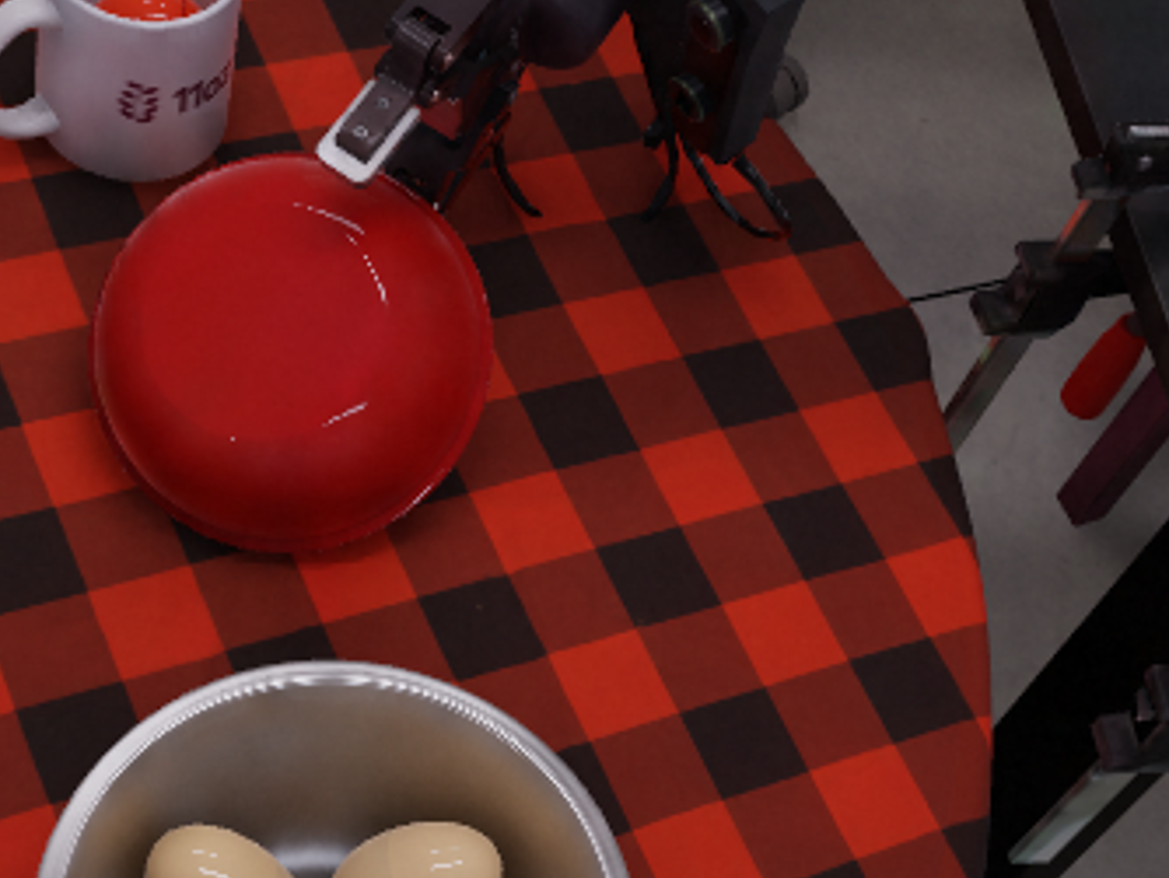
**Question:** What is the width of the red bowl near column 260, row 327?
**Answer:** 159 millimetres.

